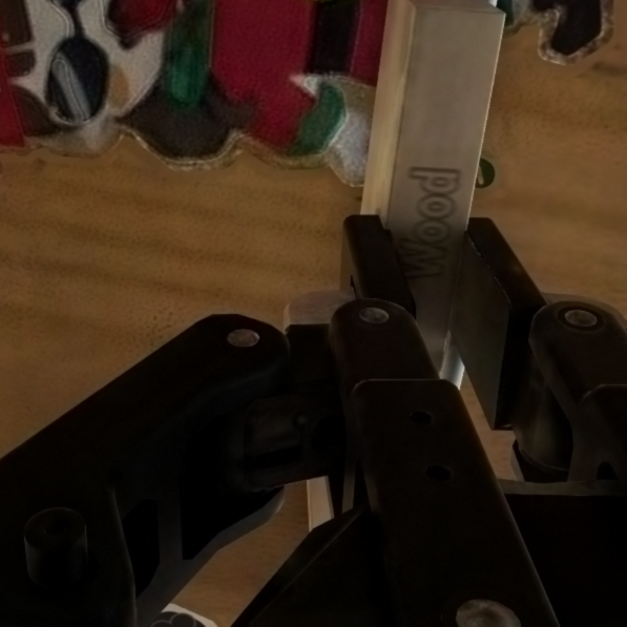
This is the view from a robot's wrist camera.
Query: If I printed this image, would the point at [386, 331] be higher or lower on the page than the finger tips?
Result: lower
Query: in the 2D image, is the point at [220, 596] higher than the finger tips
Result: no
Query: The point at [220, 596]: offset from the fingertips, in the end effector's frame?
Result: 3.7 cm to the left, 11.9 cm down, 3.6 cm forward
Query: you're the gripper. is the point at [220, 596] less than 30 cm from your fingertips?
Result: yes
